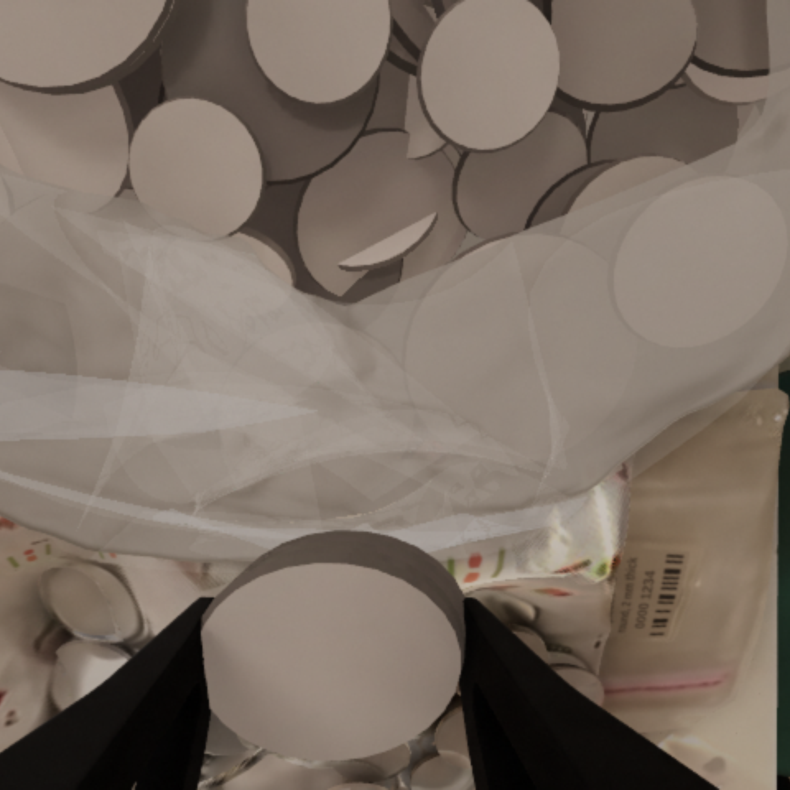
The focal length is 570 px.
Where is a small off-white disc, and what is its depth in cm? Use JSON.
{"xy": [483, 65], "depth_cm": 11.8}
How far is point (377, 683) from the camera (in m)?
0.102
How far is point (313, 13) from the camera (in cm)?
11.5
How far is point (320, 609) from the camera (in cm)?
9.5
